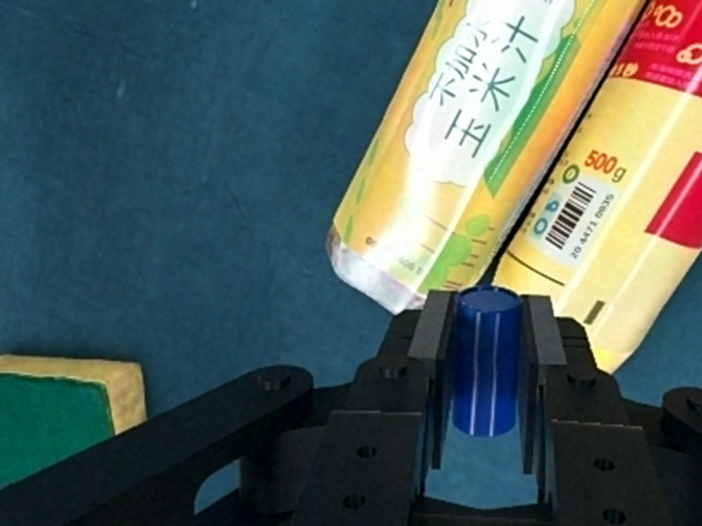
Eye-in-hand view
So how far away from us is the surface at (265, 384) in this picture? In inches, please. Format: JSON
Answer:
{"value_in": 4.4}
So how far away from us is the surface at (482, 102) in this picture? In inches, please. Format: JSON
Answer:
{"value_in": 8.3}
So how far away from us is the surface at (284, 91) in this picture? In inches, please. Format: JSON
Answer:
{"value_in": 12.1}
So how far away from us is the surface at (98, 219) in this picture? In inches, please. Format: JSON
Answer:
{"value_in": 14.9}
So how far away from us is the surface at (394, 293) in this picture? In inches, please. Format: JSON
Answer:
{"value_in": 9.7}
So how far away from us is the surface at (226, 501) in this picture? In inches, please. Format: JSON
Answer:
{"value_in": 4.7}
Distance of the surface at (635, 363) from the lens? In inches, please. Format: JSON
Answer:
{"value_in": 10.7}
